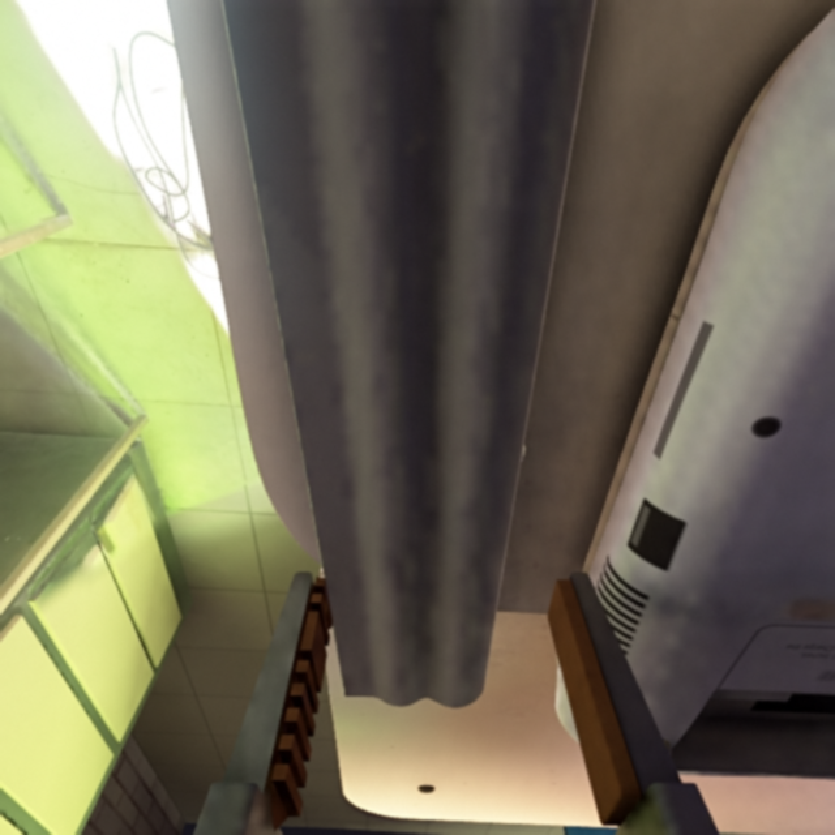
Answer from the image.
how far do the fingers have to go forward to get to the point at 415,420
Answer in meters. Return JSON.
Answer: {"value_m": 0.012}
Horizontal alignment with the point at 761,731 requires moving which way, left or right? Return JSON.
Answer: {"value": "right"}
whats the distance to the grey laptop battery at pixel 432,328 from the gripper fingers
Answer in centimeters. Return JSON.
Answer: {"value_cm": 6.1}
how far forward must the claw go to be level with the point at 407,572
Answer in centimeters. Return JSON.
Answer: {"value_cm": 1.2}
